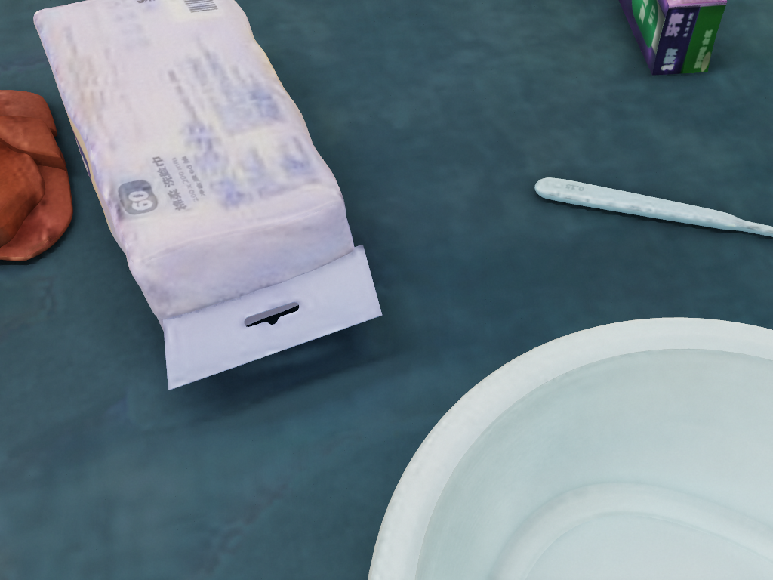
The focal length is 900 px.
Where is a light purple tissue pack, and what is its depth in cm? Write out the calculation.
Location: (187, 185)
Edges: (100, 203), (306, 126)
Size in the image = √((306 - 100)² + (203 - 126)²) = 220 px
Real size ≈ 11.1 cm
Distance = focal length · real size / size in the image = 900 · 11.1 / 220 = 45.4 cm
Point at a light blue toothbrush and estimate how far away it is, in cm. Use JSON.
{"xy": [611, 202], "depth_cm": 52.2}
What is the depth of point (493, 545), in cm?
39.3
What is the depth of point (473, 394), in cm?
35.2
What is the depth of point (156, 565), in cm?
40.6
